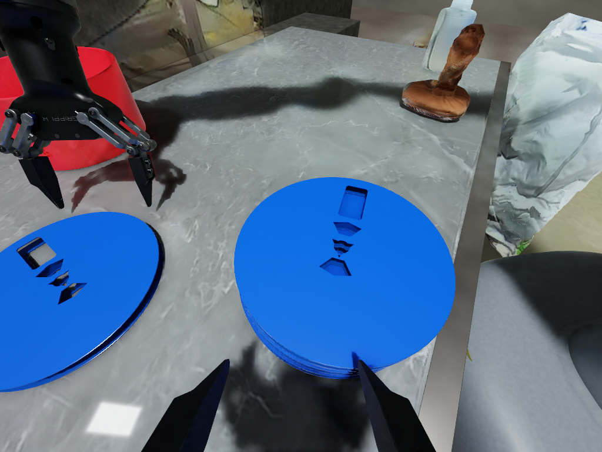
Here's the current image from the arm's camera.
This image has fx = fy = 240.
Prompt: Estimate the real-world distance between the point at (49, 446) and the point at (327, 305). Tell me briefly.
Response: Estimated: 21.7 centimeters.

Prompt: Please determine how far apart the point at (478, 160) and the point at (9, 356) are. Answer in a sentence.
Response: That's roughly 57.7 centimeters.

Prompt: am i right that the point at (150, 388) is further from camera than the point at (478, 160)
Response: No

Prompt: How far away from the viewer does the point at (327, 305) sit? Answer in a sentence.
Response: The point at (327, 305) sits about 17.0 centimeters away.

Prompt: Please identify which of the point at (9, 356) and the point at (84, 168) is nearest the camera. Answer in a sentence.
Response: I'd say the point at (9, 356).

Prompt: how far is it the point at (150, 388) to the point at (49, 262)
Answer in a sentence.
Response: That's roughly 17.3 centimeters.

